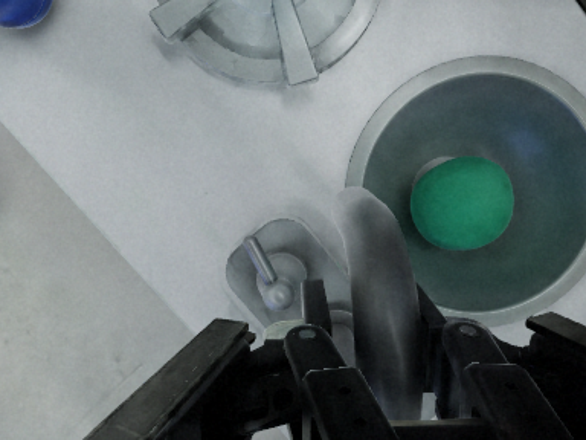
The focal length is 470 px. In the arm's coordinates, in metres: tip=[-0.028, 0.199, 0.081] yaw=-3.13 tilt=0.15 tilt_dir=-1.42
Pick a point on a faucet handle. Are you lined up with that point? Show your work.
Faucet handle: pixel (290, 266)
Spot straight below the gripper: (325, 243)
Error right in the image ≈ -0.022 m
Error up in the image ≈ -0.006 m
Image right, in the arm's axes = (cos(yaw), sin(yaw)) = (cos(-3.13), sin(-3.13)) = (-1.000, -0.012)
Image up, in the arm's axes = (-sin(yaw), cos(yaw)) = (0.012, -1.000)
Move = error right × image right + error up × image up = -0.022 × (-1.000, -0.012) + (-0.006) × (0.012, -1.000) = (0.022, 0.006) m
New position = tip + move = (-0.028, 0.199) + (0.022, 0.006) = (-0.006, 0.205) m
Length of the move = √(0.022² + 0.006²) = 0.023 m
Lined up (within 0.02 m)? 0.023 ≥ 0.02, so no
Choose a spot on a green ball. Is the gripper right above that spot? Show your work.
Green ball: pixel (464, 214)
Spot straight below the gripper: (325, 243)
Error right in the image ≈ 0.086 m
Error up in the image ≈ 0.016 m
Image right, in the arm's axes = (cos(yaw), sin(yaw)) = (cos(-3.13), sin(-3.13)) = (-1.000, -0.012)
Image up, in the arm's axes = (-sin(yaw), cos(yaw)) = (0.012, -1.000)
Move = error right × image right + error up × image up = 0.086 × (-1.000, -0.012) + 0.016 × (0.012, -1.000) = (-0.086, -0.017) m
New position = tip + move = (-0.028, 0.199) + (-0.086, -0.017) = (-0.114, 0.182) m
Length of the move = √((-0.086)² + (-0.017)²) = 0.088 m
Lined up (within 0.02 m)? 0.088 ≥ 0.02, so no
